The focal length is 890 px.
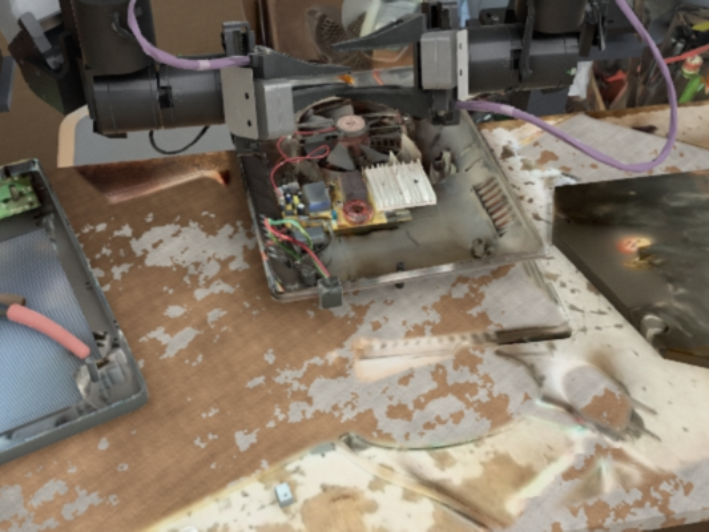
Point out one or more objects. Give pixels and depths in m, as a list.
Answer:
- red handled pliers (27, 317): 0.819 m
- white finned heatsink (410, 181): 0.944 m

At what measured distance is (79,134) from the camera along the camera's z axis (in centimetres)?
147.4

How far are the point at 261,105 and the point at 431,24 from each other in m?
0.21

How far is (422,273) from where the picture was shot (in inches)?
32.28

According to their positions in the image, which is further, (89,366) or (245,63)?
(89,366)

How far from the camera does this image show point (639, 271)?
88.1 centimetres

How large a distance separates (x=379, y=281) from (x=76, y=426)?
29.1cm

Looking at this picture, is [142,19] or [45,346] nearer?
[142,19]

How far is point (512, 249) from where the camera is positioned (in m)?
0.87

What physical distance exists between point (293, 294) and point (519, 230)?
238 mm

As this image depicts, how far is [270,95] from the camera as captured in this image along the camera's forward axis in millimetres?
636

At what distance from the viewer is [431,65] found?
0.68m

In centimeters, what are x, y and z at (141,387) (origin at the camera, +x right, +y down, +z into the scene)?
(-18.7, 10.7, 77.9)

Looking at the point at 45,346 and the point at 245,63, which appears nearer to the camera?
the point at 245,63

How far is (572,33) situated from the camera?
29.82 inches

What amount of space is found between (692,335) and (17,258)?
65.5 centimetres

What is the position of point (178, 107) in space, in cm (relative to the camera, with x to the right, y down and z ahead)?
(-13.7, -12.4, 69.5)

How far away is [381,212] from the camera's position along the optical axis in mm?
925
